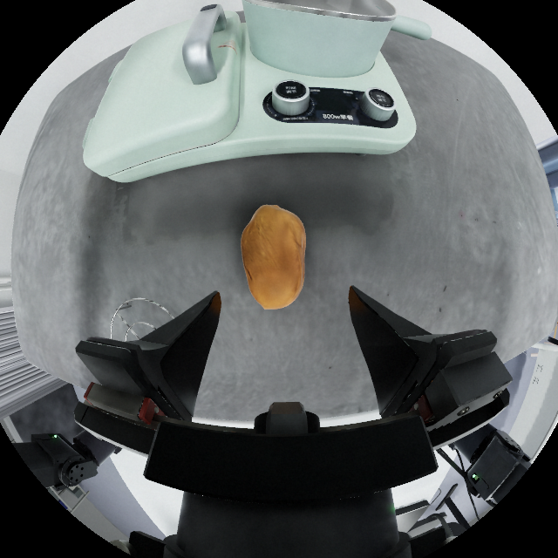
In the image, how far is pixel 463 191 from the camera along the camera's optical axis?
20.9 centimetres

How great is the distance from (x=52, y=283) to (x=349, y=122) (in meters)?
0.48

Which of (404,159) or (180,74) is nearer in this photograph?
(180,74)

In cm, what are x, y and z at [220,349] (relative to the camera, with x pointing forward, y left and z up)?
(22.2, 6.4, -7.7)

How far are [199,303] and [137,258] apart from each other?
0.17 meters

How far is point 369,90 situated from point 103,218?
13.66 inches

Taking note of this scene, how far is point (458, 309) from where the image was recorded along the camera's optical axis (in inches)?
8.50

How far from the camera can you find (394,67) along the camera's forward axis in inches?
7.93

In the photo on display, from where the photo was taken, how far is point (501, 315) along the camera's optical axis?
21.5 centimetres

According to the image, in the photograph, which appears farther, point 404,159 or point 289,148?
point 404,159

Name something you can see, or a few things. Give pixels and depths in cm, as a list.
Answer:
- brown potato (268, 270): 17.2 cm
- light green cooking appliance (255, 108): 15.5 cm

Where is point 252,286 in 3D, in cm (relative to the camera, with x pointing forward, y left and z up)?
(17.7, 2.2, -0.6)

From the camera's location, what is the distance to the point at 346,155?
211 millimetres

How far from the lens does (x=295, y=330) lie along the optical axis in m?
0.22

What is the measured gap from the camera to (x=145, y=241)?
21.9 centimetres

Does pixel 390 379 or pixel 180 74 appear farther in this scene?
pixel 180 74

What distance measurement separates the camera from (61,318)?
0.741 feet

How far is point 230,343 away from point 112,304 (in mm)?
168
